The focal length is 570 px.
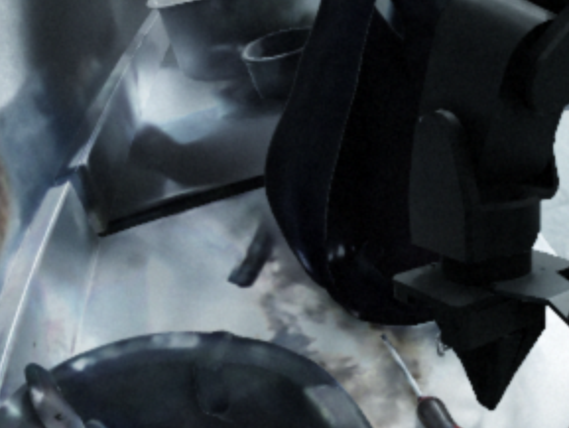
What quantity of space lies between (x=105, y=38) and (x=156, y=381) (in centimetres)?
106.5

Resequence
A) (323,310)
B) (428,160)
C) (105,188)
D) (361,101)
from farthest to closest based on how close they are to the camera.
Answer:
1. (105,188)
2. (323,310)
3. (361,101)
4. (428,160)

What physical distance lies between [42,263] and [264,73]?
60.9 cm

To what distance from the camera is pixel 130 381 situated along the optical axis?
38.6 centimetres

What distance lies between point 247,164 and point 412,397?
54.6cm

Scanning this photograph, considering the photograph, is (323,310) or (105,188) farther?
(105,188)

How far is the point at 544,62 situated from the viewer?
0.239 meters

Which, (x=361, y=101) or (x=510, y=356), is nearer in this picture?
(x=510, y=356)

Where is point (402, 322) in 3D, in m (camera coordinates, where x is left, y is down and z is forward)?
(-0.117, 0.108, 0.553)

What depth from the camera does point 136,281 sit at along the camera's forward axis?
0.751m

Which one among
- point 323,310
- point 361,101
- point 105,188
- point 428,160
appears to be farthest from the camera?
point 105,188

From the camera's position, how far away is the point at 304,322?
60.1cm

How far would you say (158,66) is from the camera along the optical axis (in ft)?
5.117

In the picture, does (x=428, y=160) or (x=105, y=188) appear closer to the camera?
(x=428, y=160)

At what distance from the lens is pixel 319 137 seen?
18.78 inches

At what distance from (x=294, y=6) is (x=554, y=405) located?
3.401 ft

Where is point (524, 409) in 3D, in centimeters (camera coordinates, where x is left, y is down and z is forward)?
(-20.4, 16.7, 43.7)

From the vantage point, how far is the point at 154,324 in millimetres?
667

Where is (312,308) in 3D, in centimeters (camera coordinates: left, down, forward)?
(-2.9, 10.3, 61.6)

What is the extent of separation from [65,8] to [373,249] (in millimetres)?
841

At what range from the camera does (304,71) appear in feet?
1.590

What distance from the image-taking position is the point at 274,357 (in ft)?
1.170

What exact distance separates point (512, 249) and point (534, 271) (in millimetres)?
32
